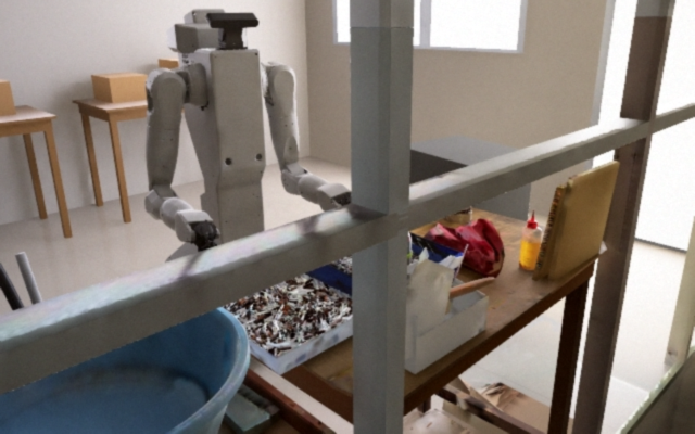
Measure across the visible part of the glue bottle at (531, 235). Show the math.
Physical size: about 13.7 cm
Endpoints: (527, 269), (534, 212)
Apparent size = sqrt((534 - 527)^2 + (269 - 212)^2) = 57 px
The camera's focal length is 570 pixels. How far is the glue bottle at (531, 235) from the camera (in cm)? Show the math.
Distance from the camera = focal length * physical size / apparent size = 570 * 13.7 / 57 = 137.0 cm
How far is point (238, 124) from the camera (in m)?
2.04
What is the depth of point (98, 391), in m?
0.96
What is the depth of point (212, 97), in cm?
198.5
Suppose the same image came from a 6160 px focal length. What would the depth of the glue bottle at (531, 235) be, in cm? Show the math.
Distance from the camera = focal length * physical size / apparent size = 6160 * 13.7 / 57 = 1480.6 cm
